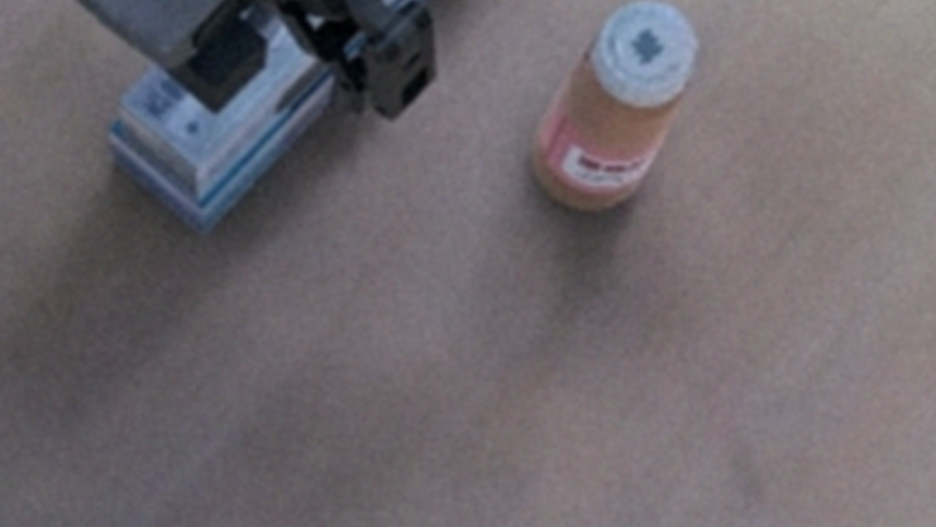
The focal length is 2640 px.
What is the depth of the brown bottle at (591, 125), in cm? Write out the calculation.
Physical span ≈ 5.0 cm
Endpoints: (553, 103), (653, 160)
Apparent span = √((653 − 553)² + (160 − 103)²) = 115 px
Depth = focal length × physical span / apparent span = 2640 × 5.0 / 115 = 114.8 cm
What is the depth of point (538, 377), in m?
1.17
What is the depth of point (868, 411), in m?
1.19
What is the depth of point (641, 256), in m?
1.19
